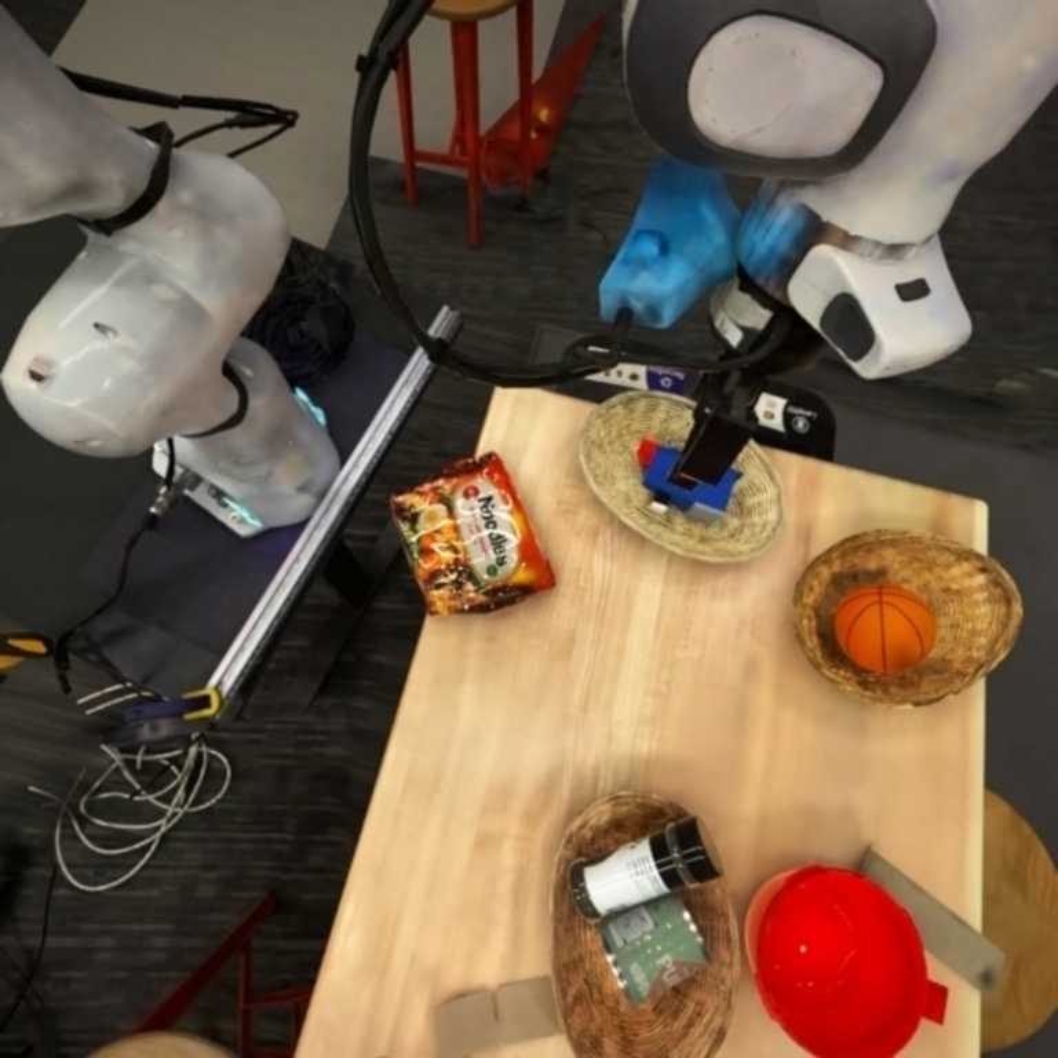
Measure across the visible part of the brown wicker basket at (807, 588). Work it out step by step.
Physical size ≈ 23.4 cm
Opposite edges: (792, 618), (1020, 618)
Size in the image = 1020 − 792 = 228 px
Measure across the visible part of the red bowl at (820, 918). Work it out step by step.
Physical size ≈ 14.4 cm
Opposite edges: (763, 1003), (914, 926)
Size in the image = √((914 − 763)² + (1003 − 926)²) = 169 px
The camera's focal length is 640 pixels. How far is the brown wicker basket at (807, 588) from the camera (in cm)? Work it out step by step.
Distance = focal length × physical size ÷ size in the image = 640 × 23.4 ÷ 228 = 65.7 cm
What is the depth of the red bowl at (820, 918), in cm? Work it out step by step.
Distance = focal length × physical size ÷ size in the image = 640 × 14.4 ÷ 169 = 54.5 cm
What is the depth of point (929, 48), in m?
0.230
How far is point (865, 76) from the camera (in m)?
0.231
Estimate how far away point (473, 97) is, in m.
1.567
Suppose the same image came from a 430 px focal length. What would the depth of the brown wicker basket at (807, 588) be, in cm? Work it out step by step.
Distance = focal length × physical size ÷ size in the image = 430 × 23.4 ÷ 228 = 44.1 cm
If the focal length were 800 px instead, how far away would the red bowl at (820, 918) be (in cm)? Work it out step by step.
Distance = focal length × physical size ÷ size in the image = 800 × 14.4 ÷ 169 = 68.2 cm
